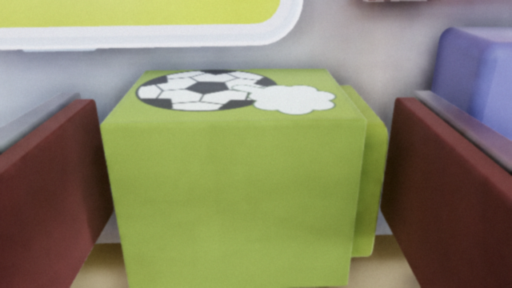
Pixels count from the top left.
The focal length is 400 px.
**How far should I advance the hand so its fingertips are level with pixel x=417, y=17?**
0.017 metres.

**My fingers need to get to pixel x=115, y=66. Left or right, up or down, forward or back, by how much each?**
0.027 metres to the left; 0.014 metres up; 0.016 metres forward.

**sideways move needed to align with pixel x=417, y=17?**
0.035 metres to the right.

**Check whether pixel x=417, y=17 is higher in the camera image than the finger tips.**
Yes.

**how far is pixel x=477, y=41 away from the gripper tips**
0.046 metres.

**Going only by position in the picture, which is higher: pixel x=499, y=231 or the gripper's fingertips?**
The gripper's fingertips.

